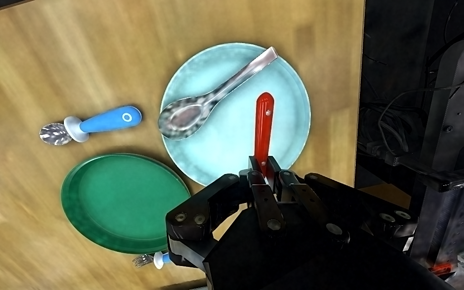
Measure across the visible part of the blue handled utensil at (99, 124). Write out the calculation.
Actual size ≈ 13.4 cm
Endpoints: (39, 135), (141, 117)
Size in pixels = √((141 - 39)² + (135 - 117)²) = 104 px
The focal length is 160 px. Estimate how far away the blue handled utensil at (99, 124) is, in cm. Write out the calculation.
Depth = focal length × actual size / size in pixels = 160 × 13.4 / 104 = 20.6 cm
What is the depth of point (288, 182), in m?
0.112
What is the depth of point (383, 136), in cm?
29.3
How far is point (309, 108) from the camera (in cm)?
19.5
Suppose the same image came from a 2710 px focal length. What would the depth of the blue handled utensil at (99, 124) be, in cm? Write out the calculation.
Depth = focal length × actual size / size in pixels = 2710 × 13.4 / 104 = 349.2 cm
